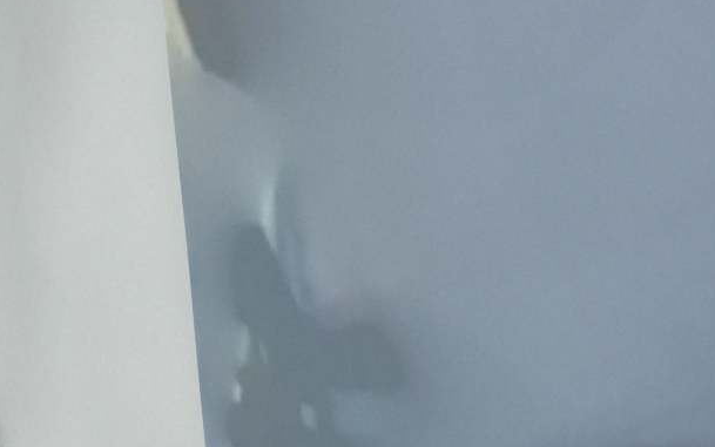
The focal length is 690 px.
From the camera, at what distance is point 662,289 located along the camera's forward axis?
94 millimetres

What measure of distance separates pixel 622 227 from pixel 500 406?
0.135ft

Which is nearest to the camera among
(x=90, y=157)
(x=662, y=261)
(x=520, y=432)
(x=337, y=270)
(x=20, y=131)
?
(x=662, y=261)

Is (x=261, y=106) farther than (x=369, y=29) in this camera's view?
Yes

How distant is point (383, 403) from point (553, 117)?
2.74 inches

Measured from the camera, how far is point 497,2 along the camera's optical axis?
0.100 m

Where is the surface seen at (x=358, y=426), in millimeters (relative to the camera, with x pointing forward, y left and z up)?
(146, 0, -43)

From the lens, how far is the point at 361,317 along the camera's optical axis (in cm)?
13.7

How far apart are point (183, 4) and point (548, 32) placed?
8.7cm

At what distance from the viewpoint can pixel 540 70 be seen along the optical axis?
3.87 inches

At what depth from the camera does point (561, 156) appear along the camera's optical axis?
9.9cm

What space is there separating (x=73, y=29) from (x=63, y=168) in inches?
1.73

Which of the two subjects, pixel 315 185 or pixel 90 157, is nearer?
pixel 315 185

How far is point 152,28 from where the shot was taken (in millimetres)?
166

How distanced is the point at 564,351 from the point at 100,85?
14.1 cm

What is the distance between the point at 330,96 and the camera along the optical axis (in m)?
0.128

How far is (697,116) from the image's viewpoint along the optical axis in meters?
0.085

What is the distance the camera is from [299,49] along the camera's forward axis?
13.0cm

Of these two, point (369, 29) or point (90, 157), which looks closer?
point (369, 29)

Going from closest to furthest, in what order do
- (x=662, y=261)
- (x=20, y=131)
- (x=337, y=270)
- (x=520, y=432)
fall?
(x=662, y=261), (x=520, y=432), (x=337, y=270), (x=20, y=131)

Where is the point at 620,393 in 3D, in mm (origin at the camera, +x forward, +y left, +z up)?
(102, -40, -26)

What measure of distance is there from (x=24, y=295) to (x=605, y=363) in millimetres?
221

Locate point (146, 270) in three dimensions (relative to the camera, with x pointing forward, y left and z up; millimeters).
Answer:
(195, 58, -13)
